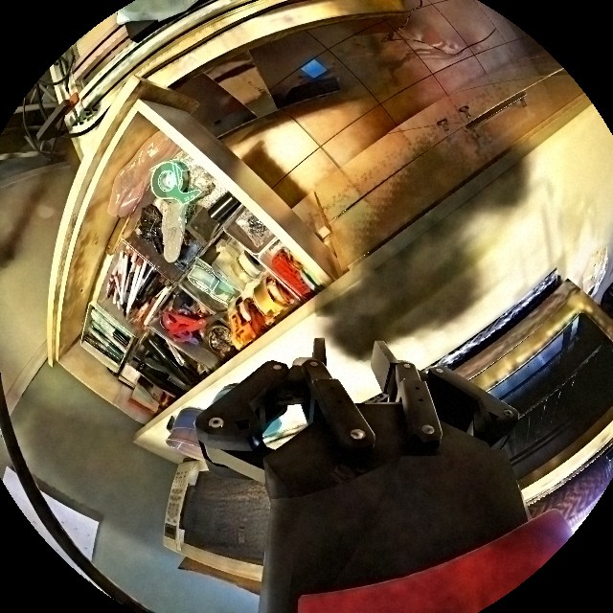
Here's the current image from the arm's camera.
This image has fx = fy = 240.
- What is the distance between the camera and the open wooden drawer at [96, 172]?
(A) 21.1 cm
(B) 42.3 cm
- A
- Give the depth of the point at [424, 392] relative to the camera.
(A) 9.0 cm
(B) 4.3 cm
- A
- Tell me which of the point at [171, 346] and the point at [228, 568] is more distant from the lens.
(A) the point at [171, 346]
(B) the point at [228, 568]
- A
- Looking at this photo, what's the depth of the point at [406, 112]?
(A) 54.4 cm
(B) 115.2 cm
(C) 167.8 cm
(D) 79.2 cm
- D
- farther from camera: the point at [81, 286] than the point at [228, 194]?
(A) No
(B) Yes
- B
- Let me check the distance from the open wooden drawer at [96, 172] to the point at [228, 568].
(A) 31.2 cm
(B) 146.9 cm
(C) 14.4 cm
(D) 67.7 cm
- D
